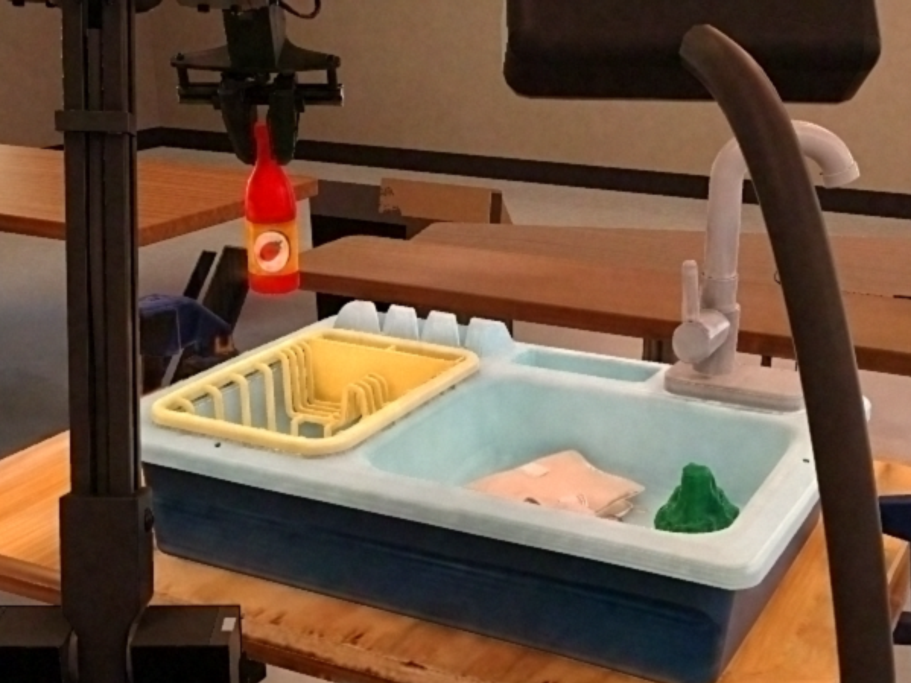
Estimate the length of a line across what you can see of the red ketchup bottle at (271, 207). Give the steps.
True size ≈ 3.2 cm
Edge pixels: (245, 209), (296, 207)
Size in pixels = √((296 - 245)² + (209 - 207)²) = 51 px
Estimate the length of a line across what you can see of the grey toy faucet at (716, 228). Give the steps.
True size ≈ 13.1 cm
Edge pixels: (697, 363), (730, 139)
Size in pixels = √((730 - 697)² + (363 - 139)²) = 226 px
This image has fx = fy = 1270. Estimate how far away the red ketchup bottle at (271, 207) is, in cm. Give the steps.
Distance = focal length × true size / size in pixels = 1270 × 3.2 / 51 = 79.7 cm
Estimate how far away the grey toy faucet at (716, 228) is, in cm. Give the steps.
Distance = focal length × true size / size in pixels = 1270 × 13.1 / 226 = 73.6 cm
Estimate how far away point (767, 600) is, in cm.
69.5
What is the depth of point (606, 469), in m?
0.793
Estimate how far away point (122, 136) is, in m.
0.427
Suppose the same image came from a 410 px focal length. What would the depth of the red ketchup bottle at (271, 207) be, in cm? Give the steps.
Distance = focal length × true size / size in pixels = 410 × 3.2 / 51 = 25.7 cm
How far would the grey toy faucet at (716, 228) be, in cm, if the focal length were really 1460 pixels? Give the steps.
Distance = focal length × true size / size in pixels = 1460 × 13.1 / 226 = 84.6 cm
